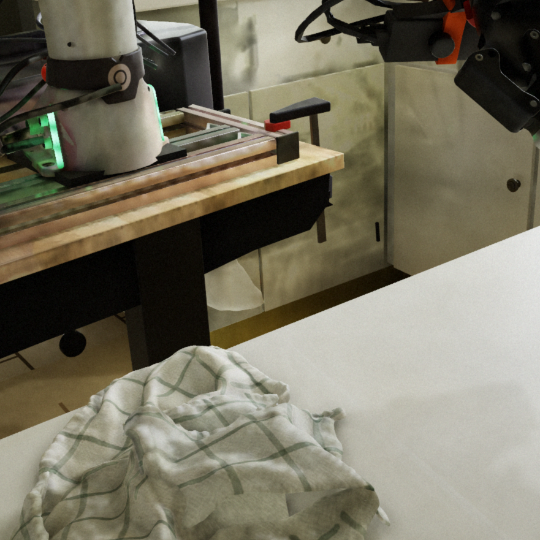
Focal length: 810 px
Query: From where the camera stands, is the white checked towel at (216, 536) or the spot at pixel (219, 160) closer?
Result: Of the spot at pixel (219, 160) and the white checked towel at (216, 536), the one nearer the lens is the white checked towel at (216, 536).
Query: how far away is the spot at pixel (139, 412) from the camera in this shot
Result: The spot at pixel (139, 412) sits 20.4 inches from the camera.
Query: The spot at pixel (517, 358) closer than 11 inches to the lens? Write 1 for yes and 0 for no.
Result: 0
Query: what depth is the spot at pixel (353, 455) at
Result: In camera coordinates, the spot at pixel (353, 455) has a depth of 21.8 inches.
Query: distance from camera to the spot at pixel (338, 71)?
Result: The estimated depth of the spot at pixel (338, 71) from the camera is 83.3 inches.
Query: How far would I have to move to get from the white checked towel at (216, 536) to the spot at pixel (338, 71) in a straight line?
Result: The actual distance between the white checked towel at (216, 536) and the spot at pixel (338, 71) is close to 71.5 inches.
Query: Roughly how far is the spot at pixel (450, 178) from the spot at pixel (517, 358) in the actual scene?
Result: The spot at pixel (517, 358) lies at a distance from the spot at pixel (450, 178) of about 59.5 inches.
Query: If I'm looking through this camera, how far away is the spot at pixel (459, 252)?
Result: The camera is separated from the spot at pixel (459, 252) by 85.0 inches.
